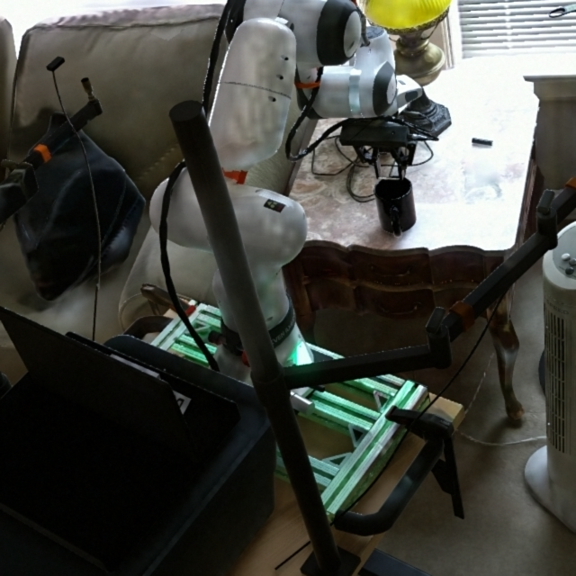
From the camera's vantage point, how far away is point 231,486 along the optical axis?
1521 mm

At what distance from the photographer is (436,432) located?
66.49 inches

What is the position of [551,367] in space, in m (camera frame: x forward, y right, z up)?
(2.119, 0.511, -0.155)

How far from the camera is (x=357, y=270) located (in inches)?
95.95

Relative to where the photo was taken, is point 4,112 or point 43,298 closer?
point 43,298

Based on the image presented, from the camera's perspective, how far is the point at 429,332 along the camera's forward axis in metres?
1.258

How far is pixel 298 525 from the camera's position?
5.528ft

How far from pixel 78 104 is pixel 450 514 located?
4.250 feet

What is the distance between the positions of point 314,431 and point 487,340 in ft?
3.695

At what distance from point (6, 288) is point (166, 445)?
118.5 centimetres

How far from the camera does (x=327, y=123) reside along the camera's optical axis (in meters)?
2.700

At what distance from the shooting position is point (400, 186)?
2361 millimetres

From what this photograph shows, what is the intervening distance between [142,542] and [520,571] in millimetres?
1139

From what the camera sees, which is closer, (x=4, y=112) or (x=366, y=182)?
(x=366, y=182)

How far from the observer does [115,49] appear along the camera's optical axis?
2.547 meters

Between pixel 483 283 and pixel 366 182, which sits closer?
pixel 483 283

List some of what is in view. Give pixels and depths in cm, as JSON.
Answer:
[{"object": "electrical cord", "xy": [352, 168], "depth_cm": 253.6}, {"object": "black mug", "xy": [398, 202], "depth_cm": 229.6}, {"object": "laptop", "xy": [141, 433], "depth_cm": 154.8}]

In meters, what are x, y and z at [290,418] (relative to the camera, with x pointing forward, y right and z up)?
(1.361, 0.003, -0.162)
